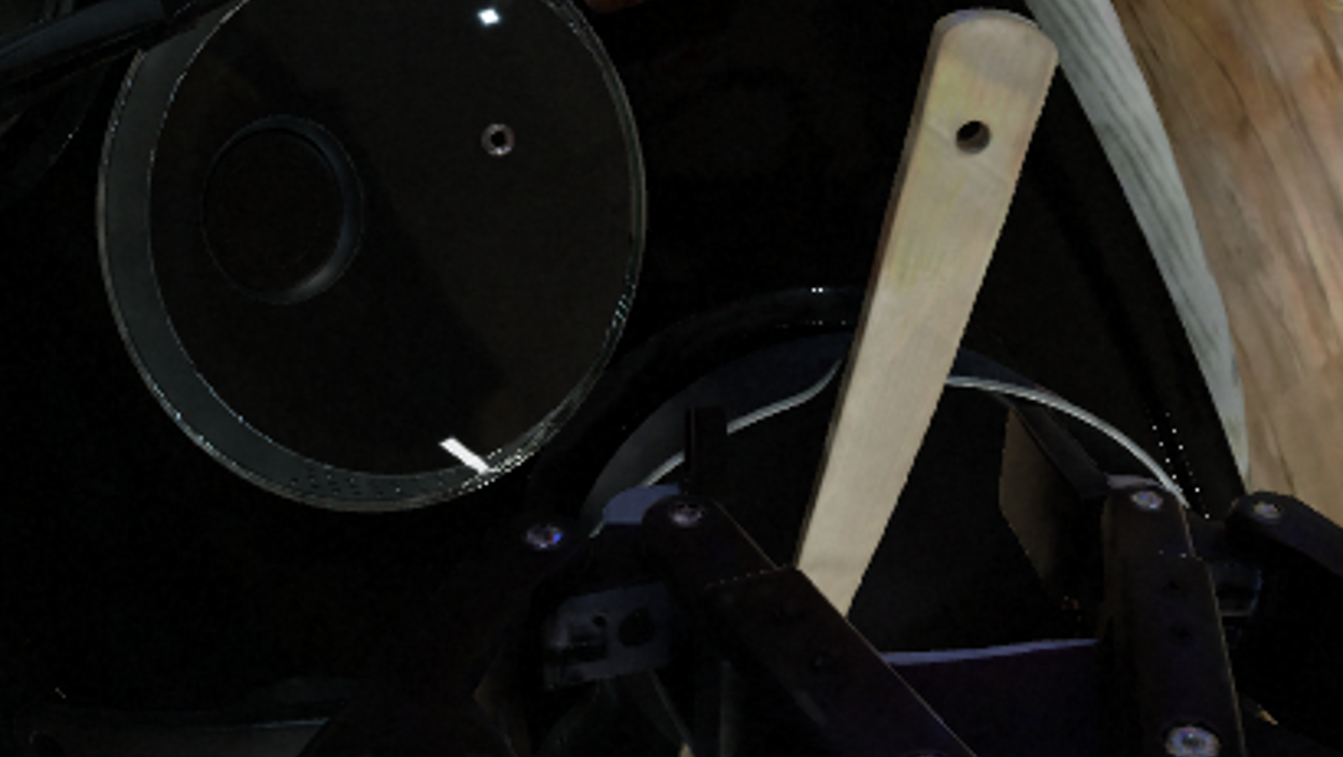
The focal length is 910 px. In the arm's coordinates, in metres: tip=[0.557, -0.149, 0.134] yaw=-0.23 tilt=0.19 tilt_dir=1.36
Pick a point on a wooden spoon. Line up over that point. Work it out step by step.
Wooden spoon: pixel (961, 237)
Where the gripper would land: (793, 347)
Error right in the picture ≈ 0.024 m
Error up in the picture ≈ 0.039 m
Picture right, in the arm's axes = (cos(yaw), sin(yaw)) = (cos(-0.23), sin(-0.23)) = (0.974, -0.228)
Picture up, in the arm's axes = (-sin(yaw), cos(yaw)) = (0.228, 0.974)
Move = error right × picture right + error up × picture up = 0.024 × (0.974, -0.228) + 0.039 × (0.228, 0.974) = (0.032, 0.033) m
Goal = tip + move = (0.557, -0.149) + (0.032, 0.033) = (0.589, -0.116) m
Length of the move = √(0.032² + 0.033²) = 0.046 m
Lined up to begin with (within 0.02 m)? 0.046 ≥ 0.02, so no
